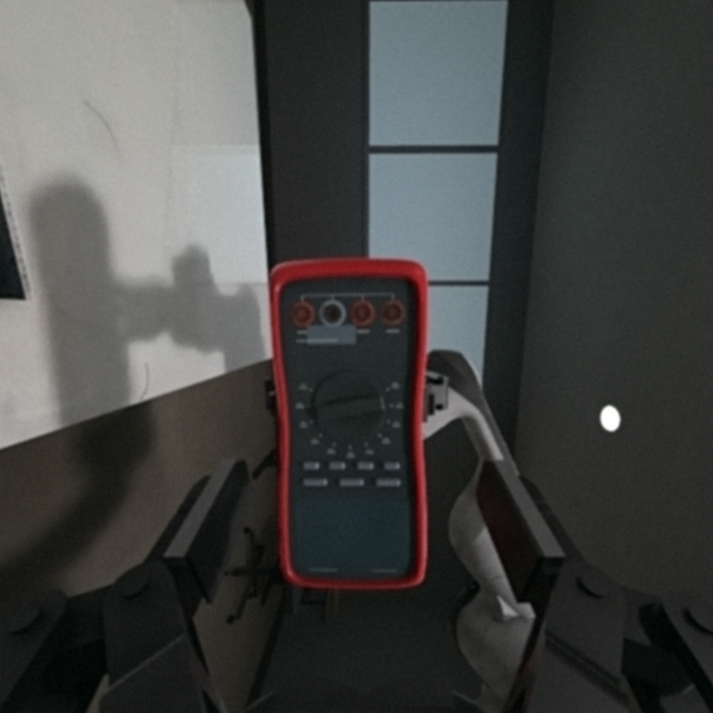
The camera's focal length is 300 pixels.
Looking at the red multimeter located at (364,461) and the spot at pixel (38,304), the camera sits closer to the red multimeter located at (364,461).
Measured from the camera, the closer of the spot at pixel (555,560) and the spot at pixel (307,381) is the spot at pixel (555,560).
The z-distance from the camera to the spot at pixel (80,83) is 319 mm.
